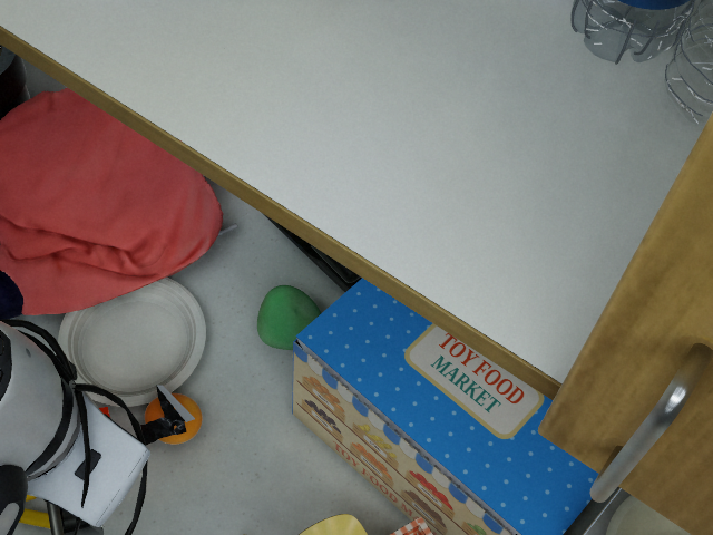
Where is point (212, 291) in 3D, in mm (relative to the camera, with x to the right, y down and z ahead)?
(-161, 27, 1091)

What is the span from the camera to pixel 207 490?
972mm

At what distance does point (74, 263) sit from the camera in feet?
3.472

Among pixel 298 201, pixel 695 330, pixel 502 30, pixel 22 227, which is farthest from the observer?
pixel 22 227

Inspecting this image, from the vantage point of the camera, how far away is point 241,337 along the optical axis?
1.063 m

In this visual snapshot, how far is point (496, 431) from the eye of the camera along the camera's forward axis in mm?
825

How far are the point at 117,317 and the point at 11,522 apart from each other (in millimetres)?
479

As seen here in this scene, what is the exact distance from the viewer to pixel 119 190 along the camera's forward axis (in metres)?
1.075

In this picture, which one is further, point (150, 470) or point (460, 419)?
point (150, 470)

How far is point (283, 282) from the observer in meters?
1.102

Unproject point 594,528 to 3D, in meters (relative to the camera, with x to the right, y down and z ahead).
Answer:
(0.237, 0.260, 0.974)

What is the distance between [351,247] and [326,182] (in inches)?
1.74

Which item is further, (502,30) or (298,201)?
(502,30)

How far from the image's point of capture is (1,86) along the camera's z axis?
3.666ft

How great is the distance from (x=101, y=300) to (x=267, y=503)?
11.18 inches

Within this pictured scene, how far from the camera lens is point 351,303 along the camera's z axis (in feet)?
2.921

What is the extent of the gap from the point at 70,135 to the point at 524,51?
2.221 ft

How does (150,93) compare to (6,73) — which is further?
(6,73)

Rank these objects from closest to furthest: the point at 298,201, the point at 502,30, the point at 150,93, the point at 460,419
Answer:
the point at 298,201 < the point at 150,93 < the point at 502,30 < the point at 460,419

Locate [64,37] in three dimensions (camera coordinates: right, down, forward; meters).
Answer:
(-0.173, -0.136, 0.580)

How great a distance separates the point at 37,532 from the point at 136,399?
6.16 inches

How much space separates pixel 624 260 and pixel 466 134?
0.114 metres

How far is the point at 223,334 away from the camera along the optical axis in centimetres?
106.3
